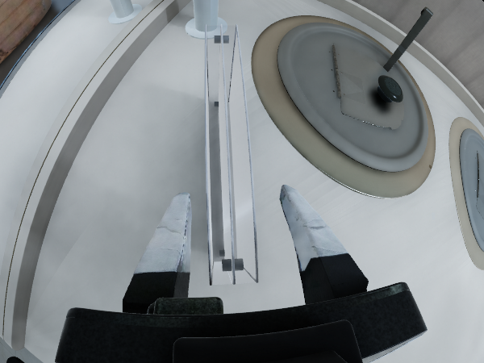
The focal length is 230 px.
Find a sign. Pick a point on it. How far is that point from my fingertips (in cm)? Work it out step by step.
Where the fingertips would meet: pixel (233, 194), depth ~ 12.3 cm
Sign: pixel (220, 103), depth ~ 11.0 cm
Ahead = object depth - fingertip depth = 11.0 - 12.3 = -1.3 cm
Right of the fingertips ~ -0.7 cm
Down from the fingertips ~ -4.7 cm
Distance = sqrt(ahead**2 + right**2 + down**2) = sqrt((-1.3)**2 + (-0.7)**2 + (-4.7)**2) = 4.9 cm
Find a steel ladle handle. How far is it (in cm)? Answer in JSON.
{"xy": [396, 54], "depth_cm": 21.4}
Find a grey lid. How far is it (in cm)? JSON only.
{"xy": [312, 57], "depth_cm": 23.4}
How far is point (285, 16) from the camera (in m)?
0.252
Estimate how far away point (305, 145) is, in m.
0.216
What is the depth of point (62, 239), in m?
0.194
